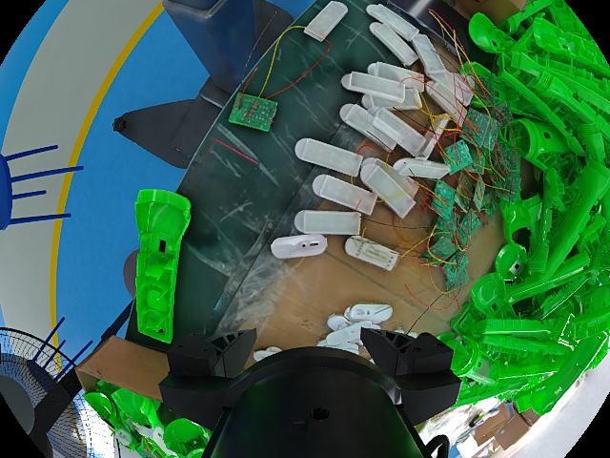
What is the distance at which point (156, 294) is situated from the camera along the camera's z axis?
20.3cm

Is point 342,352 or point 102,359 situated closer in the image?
point 342,352

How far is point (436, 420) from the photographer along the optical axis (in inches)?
13.62

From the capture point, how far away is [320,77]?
186mm

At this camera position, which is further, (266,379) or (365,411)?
(266,379)

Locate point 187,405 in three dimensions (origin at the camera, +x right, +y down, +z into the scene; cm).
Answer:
(-5.5, 8.2, 8.0)

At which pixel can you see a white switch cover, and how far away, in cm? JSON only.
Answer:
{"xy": [278, 250], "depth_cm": 21.3}

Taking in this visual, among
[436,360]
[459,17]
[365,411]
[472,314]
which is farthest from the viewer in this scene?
[472,314]

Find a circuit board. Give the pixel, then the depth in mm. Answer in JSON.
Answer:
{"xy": [458, 260], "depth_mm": 228}

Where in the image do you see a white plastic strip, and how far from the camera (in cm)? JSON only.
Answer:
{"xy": [309, 151], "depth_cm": 19.4}

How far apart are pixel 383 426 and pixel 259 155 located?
0.658 feet

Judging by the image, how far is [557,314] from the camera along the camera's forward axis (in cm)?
19.9

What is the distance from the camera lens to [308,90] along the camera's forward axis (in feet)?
0.617

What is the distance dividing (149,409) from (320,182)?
278mm

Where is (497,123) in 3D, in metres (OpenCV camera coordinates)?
(0.205, -0.113, 0.178)

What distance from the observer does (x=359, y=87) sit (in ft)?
0.589

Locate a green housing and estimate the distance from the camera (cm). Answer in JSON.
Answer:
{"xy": [157, 216], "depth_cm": 18.9}

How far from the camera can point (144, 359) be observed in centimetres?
20.2

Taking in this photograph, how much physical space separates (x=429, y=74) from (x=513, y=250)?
253 mm

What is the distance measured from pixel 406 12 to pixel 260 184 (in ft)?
0.793

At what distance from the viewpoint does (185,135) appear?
78.1 centimetres
